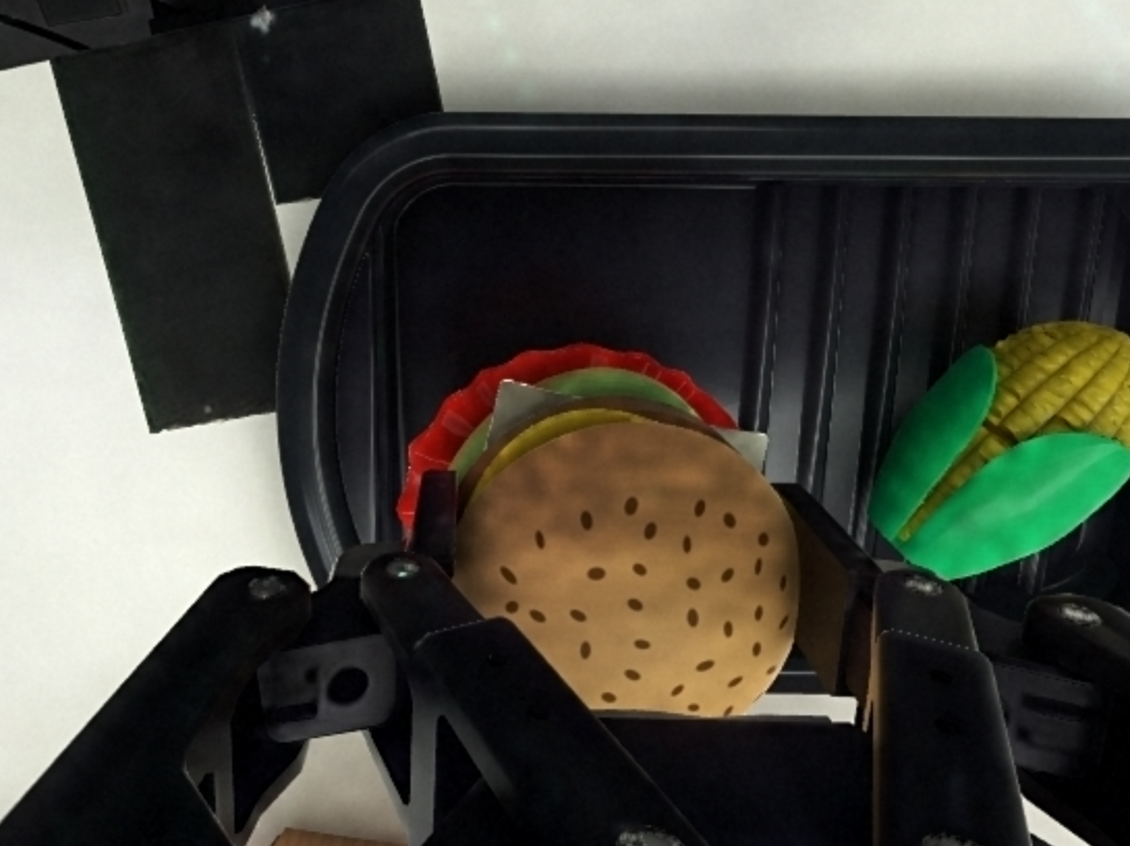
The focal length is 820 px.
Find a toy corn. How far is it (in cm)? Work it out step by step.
Position in the image: (961, 473)
Edge pixels: (905, 557), (1127, 335)
Apparent size = √((1127 − 905)² + (557 − 335)²) = 314 px
Actual size ≈ 7.5 cm
Distance from the camera = focal length × actual size ÷ apparent size = 820 × 7.5 ÷ 314 = 19.6 cm
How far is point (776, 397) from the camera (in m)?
0.232
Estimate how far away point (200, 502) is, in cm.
24.1
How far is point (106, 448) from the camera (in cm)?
23.8
